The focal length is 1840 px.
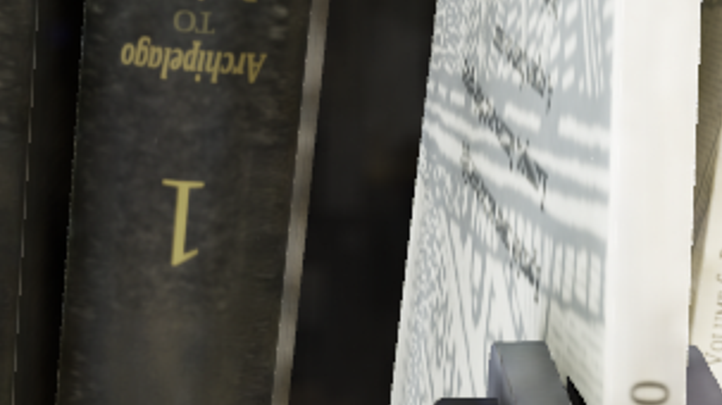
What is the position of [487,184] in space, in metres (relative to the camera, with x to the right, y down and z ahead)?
(0.014, -0.002, 0.200)

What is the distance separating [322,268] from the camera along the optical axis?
556 mm

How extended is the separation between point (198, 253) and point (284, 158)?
0.073 ft

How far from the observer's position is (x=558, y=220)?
0.159 metres

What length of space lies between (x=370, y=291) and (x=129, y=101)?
254mm

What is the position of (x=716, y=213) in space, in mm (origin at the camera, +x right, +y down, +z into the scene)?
(62, 2, 325)

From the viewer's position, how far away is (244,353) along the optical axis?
12.77 inches

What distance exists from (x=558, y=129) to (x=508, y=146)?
0.087 ft

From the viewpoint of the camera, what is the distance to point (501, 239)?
187 mm

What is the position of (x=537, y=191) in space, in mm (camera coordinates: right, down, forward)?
(16, -1, 169)

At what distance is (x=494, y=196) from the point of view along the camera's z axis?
0.194 m

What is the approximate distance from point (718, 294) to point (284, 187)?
7.9 centimetres

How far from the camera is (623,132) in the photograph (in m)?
0.139

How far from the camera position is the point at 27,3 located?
30.0 cm

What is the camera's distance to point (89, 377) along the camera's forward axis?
322 millimetres

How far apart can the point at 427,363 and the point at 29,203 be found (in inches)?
3.92

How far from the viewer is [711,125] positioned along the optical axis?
1.076 ft
